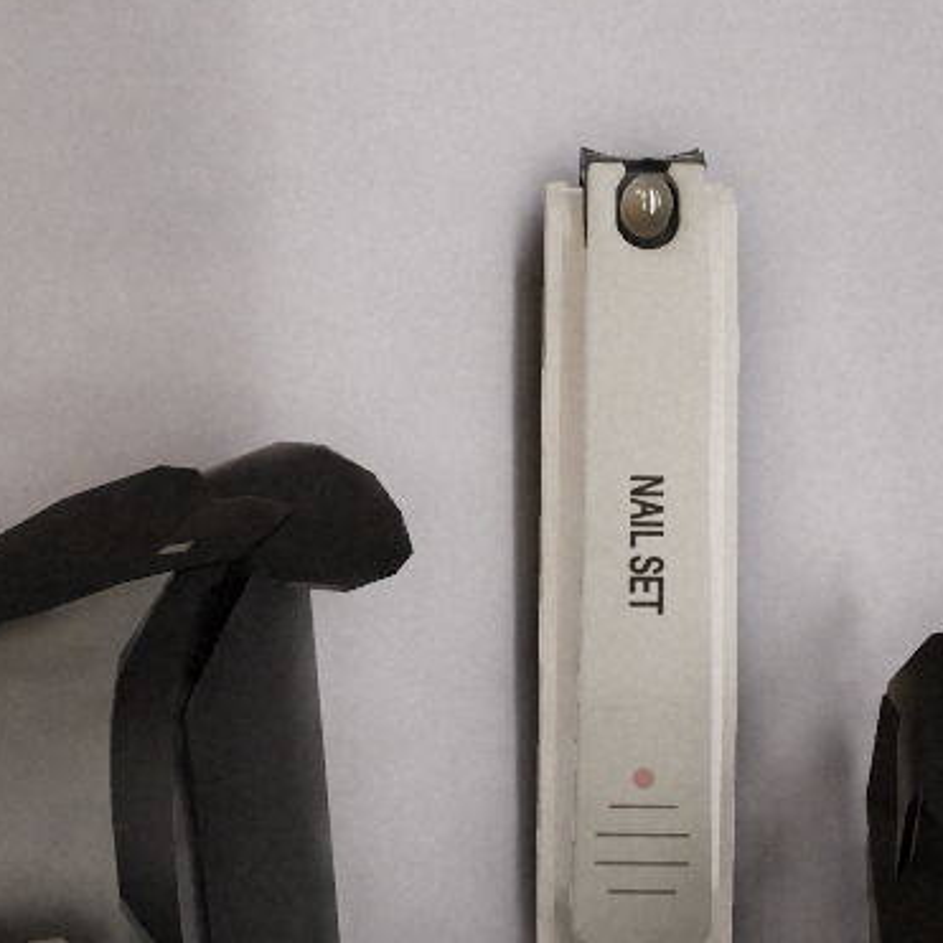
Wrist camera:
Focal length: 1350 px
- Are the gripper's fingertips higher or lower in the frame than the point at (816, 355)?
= Lower.
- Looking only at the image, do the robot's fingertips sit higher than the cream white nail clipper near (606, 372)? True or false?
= False.
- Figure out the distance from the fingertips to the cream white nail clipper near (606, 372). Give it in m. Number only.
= 0.027
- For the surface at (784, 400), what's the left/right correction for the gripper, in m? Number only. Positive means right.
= 0.016
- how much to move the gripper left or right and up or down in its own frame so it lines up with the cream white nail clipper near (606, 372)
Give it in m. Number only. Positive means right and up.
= [-0.001, 0.025]
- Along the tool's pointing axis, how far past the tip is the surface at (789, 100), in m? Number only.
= 0.036
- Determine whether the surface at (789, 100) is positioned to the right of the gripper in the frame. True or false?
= True.
